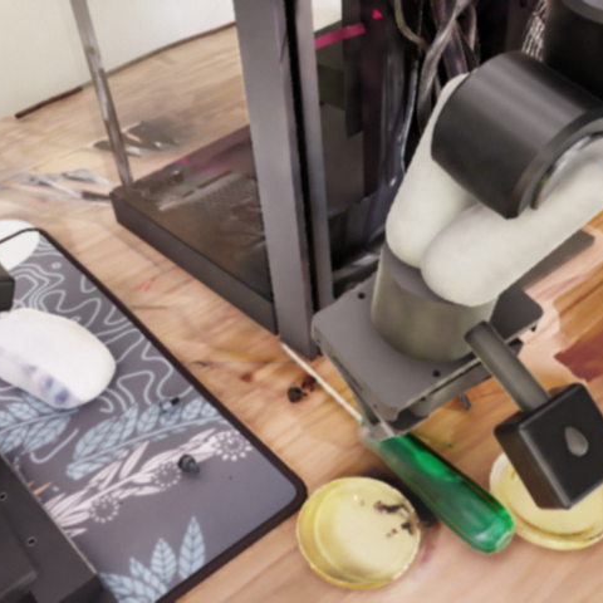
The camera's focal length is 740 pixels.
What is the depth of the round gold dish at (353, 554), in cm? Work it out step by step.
Real size ≈ 7.1 cm
Opposite edges: (296, 533), (420, 533)
Apparent size = 420 - 296 = 124 px
Distance = focal length · real size / apparent size = 740 · 7.1 / 124 = 42.4 cm
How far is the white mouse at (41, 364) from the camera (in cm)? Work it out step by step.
Real size ≈ 5.9 cm
Opposite edges: (27, 391), (66, 319)
Apparent size = √((66 - 27)² + (391 - 319)²) = 82 px
Distance = focal length · real size / apparent size = 740 · 5.9 / 82 = 53.2 cm
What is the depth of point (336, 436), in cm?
48.2
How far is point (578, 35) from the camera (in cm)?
27.0
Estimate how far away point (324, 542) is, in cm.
42.2
